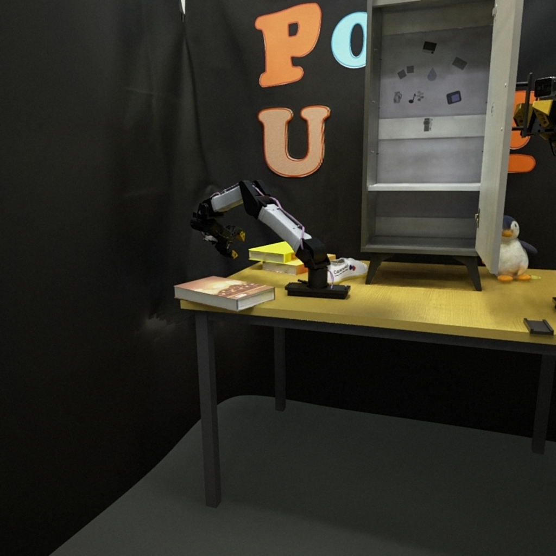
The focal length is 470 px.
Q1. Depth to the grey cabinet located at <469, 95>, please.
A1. 1.65m

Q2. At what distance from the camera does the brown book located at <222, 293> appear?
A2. 1.38m

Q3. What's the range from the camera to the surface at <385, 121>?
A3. 1.74m

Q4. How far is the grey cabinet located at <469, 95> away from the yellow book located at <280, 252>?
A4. 0.86m

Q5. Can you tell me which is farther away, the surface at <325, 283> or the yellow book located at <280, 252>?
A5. the yellow book located at <280, 252>

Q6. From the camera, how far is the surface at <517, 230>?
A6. 1.62m

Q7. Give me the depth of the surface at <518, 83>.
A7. 1.07m

